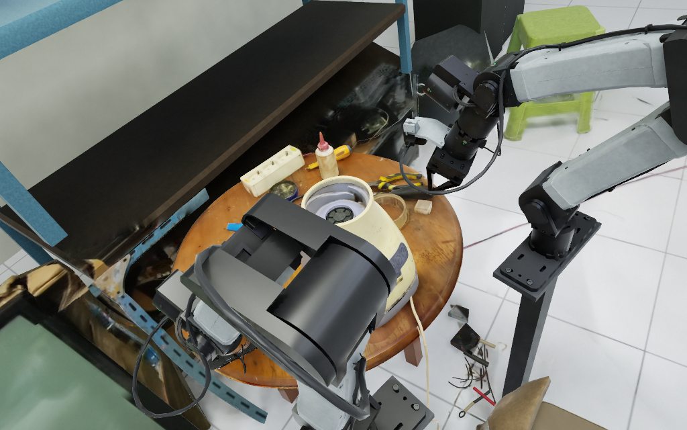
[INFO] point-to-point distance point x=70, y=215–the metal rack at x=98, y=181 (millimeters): 121
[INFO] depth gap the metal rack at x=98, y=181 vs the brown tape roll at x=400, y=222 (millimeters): 248
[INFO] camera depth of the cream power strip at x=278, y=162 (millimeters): 1037
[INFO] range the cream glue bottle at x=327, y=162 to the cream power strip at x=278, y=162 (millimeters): 138
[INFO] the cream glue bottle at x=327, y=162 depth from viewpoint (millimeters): 970
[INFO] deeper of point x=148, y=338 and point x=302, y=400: point x=148, y=338
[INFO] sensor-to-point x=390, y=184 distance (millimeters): 939
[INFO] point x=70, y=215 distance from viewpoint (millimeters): 1023
